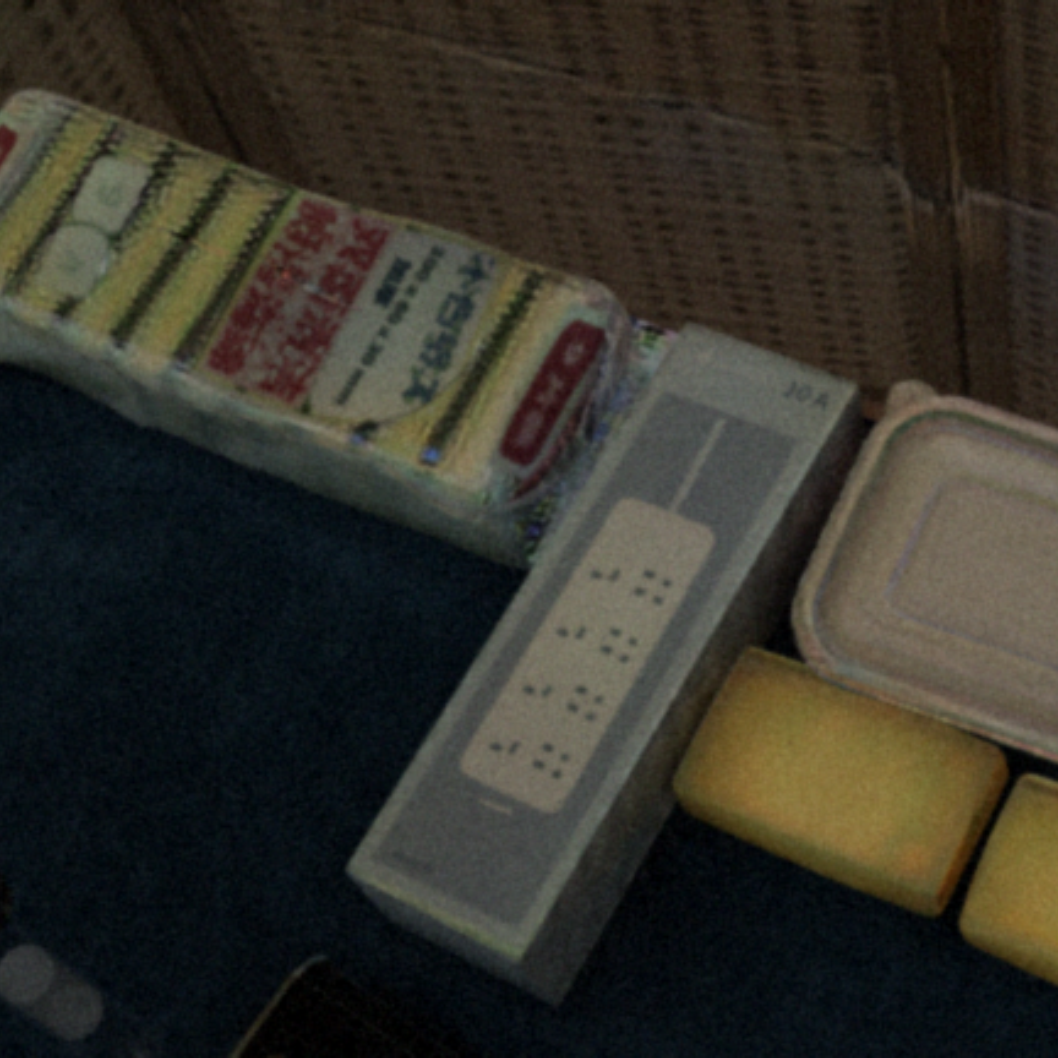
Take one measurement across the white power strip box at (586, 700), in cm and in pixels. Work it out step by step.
Actual size ≈ 26.5 cm
Opposite edges: (445, 948), (783, 357)
Size in pixels = √((783 − 445)² + (948 − 357)²) = 681 px
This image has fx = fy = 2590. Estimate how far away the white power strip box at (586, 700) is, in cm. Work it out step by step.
Distance from the camera = focal length × actual size ÷ size in pixels = 2590 × 26.5 ÷ 681 = 100.8 cm
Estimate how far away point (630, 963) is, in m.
0.99
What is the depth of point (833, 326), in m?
1.82
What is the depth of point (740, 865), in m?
0.99
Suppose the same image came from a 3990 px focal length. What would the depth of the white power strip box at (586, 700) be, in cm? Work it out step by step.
Distance from the camera = focal length × actual size ÷ size in pixels = 3990 × 26.5 ÷ 681 = 155.3 cm
